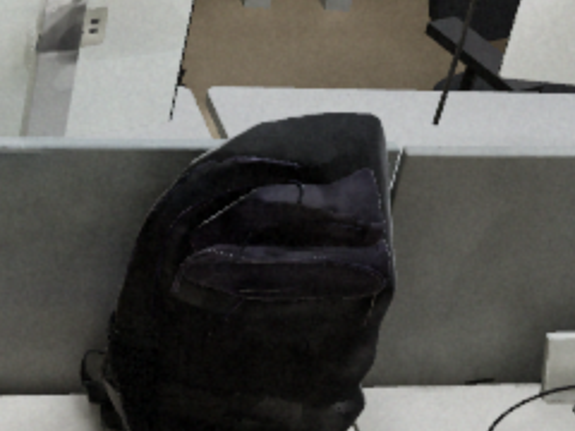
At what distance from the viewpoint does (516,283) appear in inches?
121.97

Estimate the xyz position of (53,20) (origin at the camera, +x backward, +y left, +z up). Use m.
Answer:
(-3.053, 0.332, 0.277)

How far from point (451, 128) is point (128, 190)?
1.092 m

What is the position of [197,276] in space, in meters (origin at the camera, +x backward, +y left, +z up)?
(-2.735, 0.114, -0.078)

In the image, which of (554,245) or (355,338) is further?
(554,245)

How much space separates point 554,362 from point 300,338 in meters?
0.483

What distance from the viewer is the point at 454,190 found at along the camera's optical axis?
2.962 meters

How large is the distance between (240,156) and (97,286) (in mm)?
319

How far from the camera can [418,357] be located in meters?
3.132

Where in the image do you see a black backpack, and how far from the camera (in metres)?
(216, 331), 2.835 metres

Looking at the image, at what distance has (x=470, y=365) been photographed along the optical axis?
3.170 m

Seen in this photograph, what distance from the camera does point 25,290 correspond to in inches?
112.92

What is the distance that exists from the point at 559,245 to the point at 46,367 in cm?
74.5

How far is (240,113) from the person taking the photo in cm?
368.3

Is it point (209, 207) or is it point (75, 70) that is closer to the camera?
point (209, 207)

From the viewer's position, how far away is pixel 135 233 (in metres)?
2.863

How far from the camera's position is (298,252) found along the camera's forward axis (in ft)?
8.933
